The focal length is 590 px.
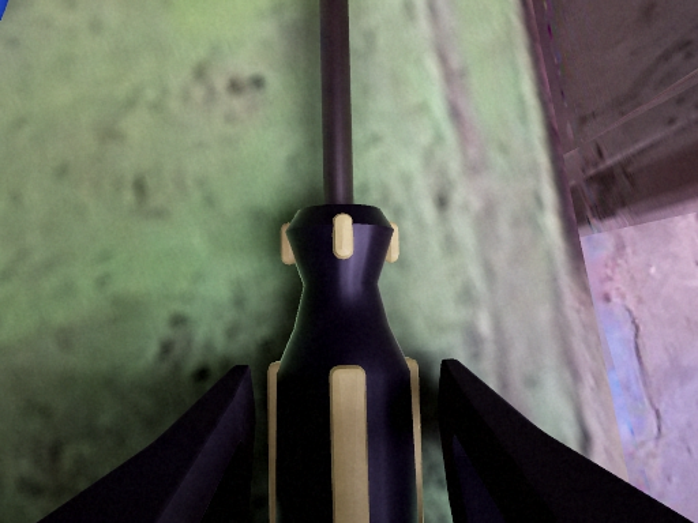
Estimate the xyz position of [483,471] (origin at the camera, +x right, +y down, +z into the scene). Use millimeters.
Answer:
(19, 30, 84)

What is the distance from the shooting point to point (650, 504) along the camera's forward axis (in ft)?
0.202

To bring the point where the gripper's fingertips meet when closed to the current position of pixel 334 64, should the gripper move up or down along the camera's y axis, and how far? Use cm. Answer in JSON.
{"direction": "up", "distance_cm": 6.2}

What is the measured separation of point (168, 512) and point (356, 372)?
0.039m

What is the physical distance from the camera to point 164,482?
6.8cm

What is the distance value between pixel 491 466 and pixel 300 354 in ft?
0.121

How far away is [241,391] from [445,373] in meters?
0.037

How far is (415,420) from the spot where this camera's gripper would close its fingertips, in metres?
0.017

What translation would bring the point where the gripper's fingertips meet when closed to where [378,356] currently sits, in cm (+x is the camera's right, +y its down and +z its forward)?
(0.6, -0.9, -1.6)

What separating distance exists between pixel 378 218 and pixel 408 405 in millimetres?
34

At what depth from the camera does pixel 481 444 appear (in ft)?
0.276

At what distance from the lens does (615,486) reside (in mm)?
65

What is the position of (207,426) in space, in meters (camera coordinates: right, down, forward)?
(-0.020, 0.024, 0.083)

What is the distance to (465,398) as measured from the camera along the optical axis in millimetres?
92

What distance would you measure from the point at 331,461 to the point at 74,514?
0.139 ft

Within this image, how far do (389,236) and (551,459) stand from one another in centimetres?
4.9

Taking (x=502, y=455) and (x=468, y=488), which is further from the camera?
(x=468, y=488)

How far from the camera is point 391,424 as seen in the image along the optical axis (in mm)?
99

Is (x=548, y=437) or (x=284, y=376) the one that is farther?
(x=284, y=376)

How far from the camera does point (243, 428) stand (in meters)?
0.104

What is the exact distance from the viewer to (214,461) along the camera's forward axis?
0.274ft

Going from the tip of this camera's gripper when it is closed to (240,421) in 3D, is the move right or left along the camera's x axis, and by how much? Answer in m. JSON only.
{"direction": "left", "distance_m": 0.018}

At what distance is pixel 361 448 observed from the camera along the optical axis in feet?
0.310

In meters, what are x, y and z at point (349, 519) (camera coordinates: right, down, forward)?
(0.000, 0.041, 0.093)

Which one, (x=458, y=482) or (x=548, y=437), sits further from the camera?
(x=458, y=482)
